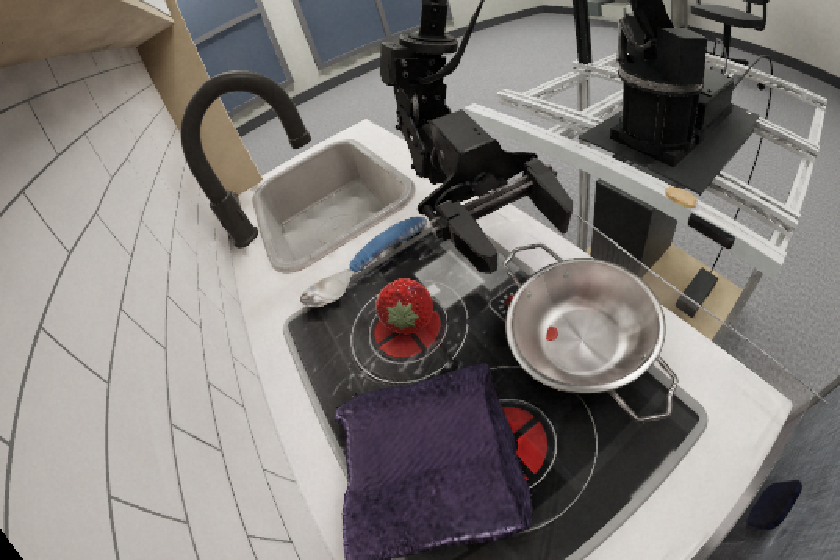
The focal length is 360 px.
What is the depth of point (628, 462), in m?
0.155
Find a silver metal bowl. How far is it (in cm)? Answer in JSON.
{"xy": [603, 305], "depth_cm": 23.0}
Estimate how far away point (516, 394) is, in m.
0.206
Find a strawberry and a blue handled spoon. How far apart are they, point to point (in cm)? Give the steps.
Strawberry: at (410, 310), depth ~ 23.7 cm
Blue handled spoon: at (413, 226), depth ~ 33.2 cm
Offset across the image ~ 5.9 cm
Depth offset = 33.2 - 23.7 = 9.5 cm
Straight-line distance = sqrt(offset across the image**2 + depth offset**2) = sqrt(5.9**2 + 9.5**2) = 11.2 cm
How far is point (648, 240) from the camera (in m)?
0.745
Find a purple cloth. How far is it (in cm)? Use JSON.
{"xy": [435, 493], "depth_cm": 15.9}
